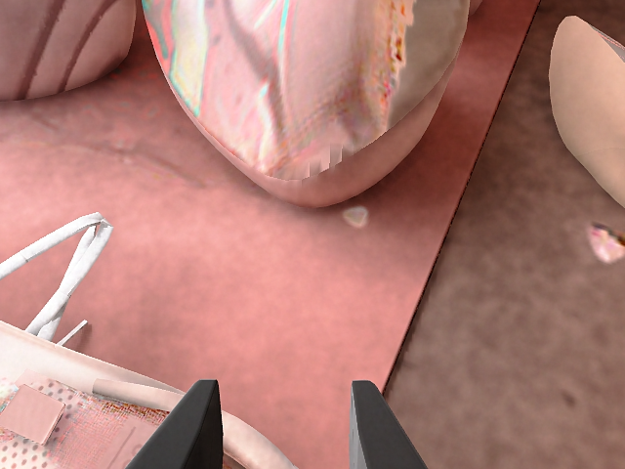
The real-world distance between the surface at (82, 250) and the surface at (588, 159) is approximately 0.298 metres.
The camera is separated from the surface at (593, 70) by 0.412 metres.
The distance from the camera to the surface at (588, 159) minus the distance to the surface at (334, 166) comes out to 0.090 metres.
Looking at the surface at (174, 457) and the surface at (82, 250), the camera sits closer to the surface at (174, 457).
